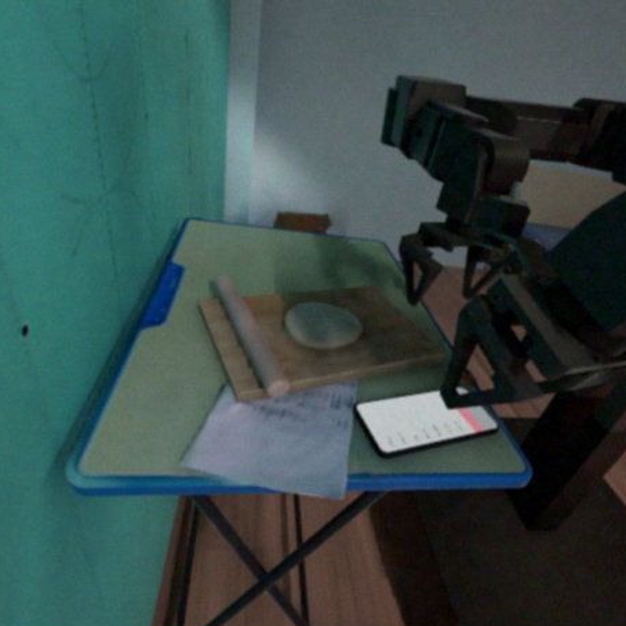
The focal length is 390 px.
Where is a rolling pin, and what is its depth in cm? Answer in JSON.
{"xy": [258, 346], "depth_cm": 44.9}
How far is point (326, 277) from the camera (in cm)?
72.9
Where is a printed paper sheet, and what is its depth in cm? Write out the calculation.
Position in the image: (259, 454)
Endpoints: (204, 423), (349, 439)
Size in the image = √((349 - 204)² + (439 - 423)²) = 146 px
Actual size ≈ 14.9 cm
Depth = focal length × actual size / size in the image = 390 × 14.9 / 146 = 39.8 cm
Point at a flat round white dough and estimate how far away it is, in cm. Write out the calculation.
Position in the image: (319, 316)
Endpoints: (284, 321), (362, 330)
Size in the image = √((362 - 284)² + (330 - 321)²) = 79 px
Actual size ≈ 10.9 cm
Depth = focal length × actual size / size in the image = 390 × 10.9 / 79 = 53.8 cm
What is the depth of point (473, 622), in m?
0.764
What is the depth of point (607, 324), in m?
0.191
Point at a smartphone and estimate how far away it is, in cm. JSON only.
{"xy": [392, 432], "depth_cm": 42.3}
